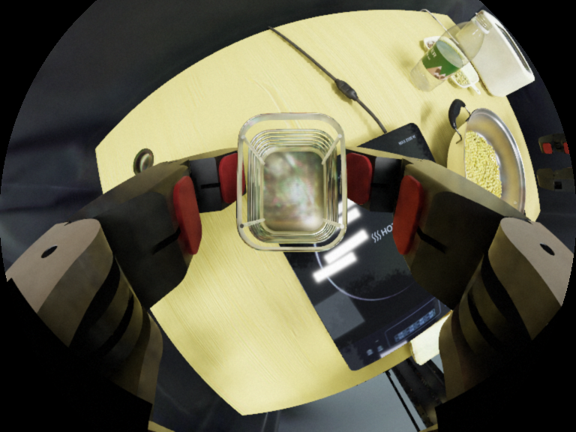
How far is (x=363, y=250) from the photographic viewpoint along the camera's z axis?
0.255 meters

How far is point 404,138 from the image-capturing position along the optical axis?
24.7cm

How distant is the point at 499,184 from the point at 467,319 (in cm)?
53.6

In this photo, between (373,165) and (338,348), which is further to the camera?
(338,348)

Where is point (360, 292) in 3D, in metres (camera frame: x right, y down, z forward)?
(0.104, 0.109, 0.258)

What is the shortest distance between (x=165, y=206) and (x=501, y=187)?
0.613 m

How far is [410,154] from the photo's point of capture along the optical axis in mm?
248

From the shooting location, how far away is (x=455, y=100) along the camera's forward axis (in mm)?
216

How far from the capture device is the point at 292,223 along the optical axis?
0.729ft

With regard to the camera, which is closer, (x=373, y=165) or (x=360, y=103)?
(x=373, y=165)

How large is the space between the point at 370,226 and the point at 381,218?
0.062 feet

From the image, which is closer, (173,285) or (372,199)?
(173,285)

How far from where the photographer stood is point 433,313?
25.8cm

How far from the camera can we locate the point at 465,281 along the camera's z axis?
4.7cm

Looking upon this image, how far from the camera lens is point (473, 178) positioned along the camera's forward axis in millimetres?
283

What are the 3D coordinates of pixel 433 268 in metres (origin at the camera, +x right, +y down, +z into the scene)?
(0.056, 0.020, 0.060)

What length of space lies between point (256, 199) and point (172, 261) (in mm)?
130
